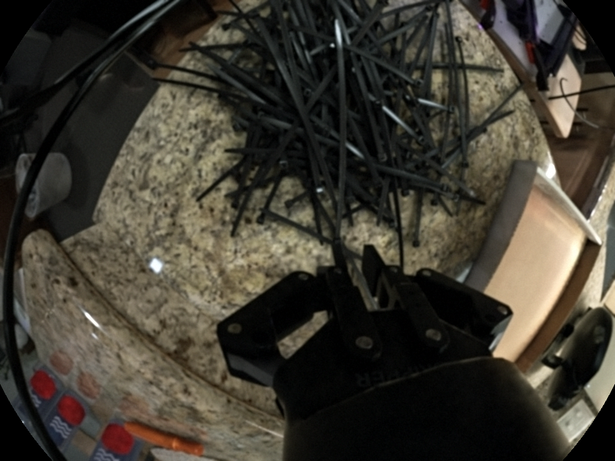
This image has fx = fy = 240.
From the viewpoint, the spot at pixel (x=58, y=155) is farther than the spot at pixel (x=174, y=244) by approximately 66.8 cm.
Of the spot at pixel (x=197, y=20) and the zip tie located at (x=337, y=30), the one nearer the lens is the zip tie located at (x=337, y=30).
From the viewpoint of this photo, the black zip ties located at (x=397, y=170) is 17.3 cm away.
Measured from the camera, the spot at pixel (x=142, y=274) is 22.0 cm away.
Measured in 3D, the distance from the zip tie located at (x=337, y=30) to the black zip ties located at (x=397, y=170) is 11.9 cm.
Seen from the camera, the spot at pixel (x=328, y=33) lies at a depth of 14.1 cm.
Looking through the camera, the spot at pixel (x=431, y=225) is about 21.8 cm away.
